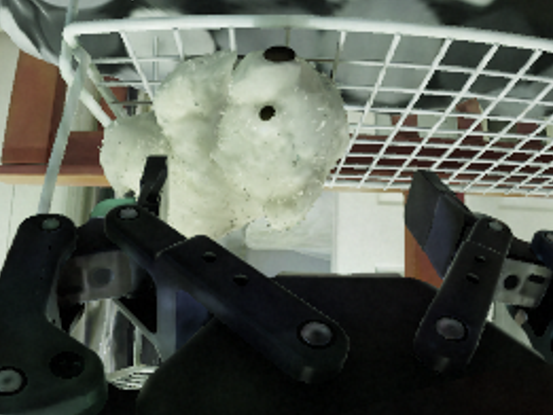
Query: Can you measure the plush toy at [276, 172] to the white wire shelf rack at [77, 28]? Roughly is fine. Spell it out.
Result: twelve centimetres
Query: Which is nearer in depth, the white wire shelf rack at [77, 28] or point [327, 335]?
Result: point [327, 335]
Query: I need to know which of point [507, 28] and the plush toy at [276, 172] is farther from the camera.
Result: point [507, 28]
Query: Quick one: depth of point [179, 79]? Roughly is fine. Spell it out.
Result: twenty-three centimetres
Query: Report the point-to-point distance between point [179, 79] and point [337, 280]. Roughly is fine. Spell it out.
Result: sixteen centimetres
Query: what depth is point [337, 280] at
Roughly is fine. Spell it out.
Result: ten centimetres
